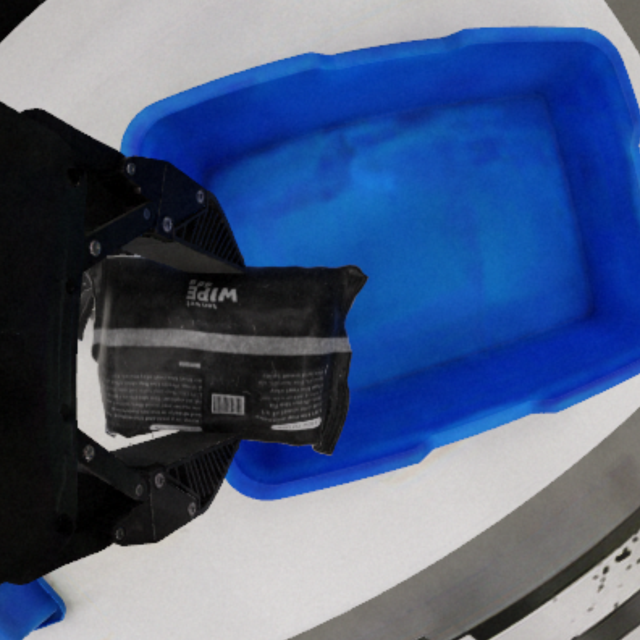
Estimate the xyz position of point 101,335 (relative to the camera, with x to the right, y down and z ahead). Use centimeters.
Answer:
(-10.5, 0.8, 19.3)

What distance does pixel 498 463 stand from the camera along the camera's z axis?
33.2cm

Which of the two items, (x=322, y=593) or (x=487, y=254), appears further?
(x=322, y=593)

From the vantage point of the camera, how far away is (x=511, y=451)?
33.0cm

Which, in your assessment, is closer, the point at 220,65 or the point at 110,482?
the point at 110,482

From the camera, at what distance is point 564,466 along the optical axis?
1.098ft

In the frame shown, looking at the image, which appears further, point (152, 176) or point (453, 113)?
point (453, 113)

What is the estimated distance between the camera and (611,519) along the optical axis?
3.944 feet

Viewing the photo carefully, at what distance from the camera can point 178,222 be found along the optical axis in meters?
0.135

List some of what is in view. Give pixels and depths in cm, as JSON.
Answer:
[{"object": "black packet", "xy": [261, 366], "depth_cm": 17.8}]

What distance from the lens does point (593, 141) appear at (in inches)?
9.74

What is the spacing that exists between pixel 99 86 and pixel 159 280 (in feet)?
0.696

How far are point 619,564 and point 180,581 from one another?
173.2 centimetres

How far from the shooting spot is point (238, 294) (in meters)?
0.183

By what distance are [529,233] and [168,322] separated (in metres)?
0.259

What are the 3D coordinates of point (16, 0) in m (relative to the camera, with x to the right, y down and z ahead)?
(-0.548, -0.538, 0.492)

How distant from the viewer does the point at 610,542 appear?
1.221m

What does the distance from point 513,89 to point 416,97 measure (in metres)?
0.078
